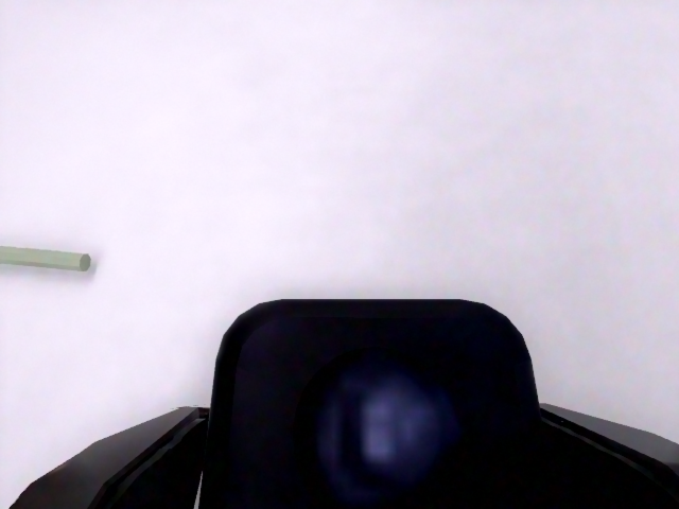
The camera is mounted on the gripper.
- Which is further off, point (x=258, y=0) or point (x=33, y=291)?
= point (x=258, y=0)
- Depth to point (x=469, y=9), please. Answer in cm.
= 12.0
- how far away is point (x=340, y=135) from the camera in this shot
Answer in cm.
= 10.2
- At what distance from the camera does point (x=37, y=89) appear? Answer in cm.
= 10.7
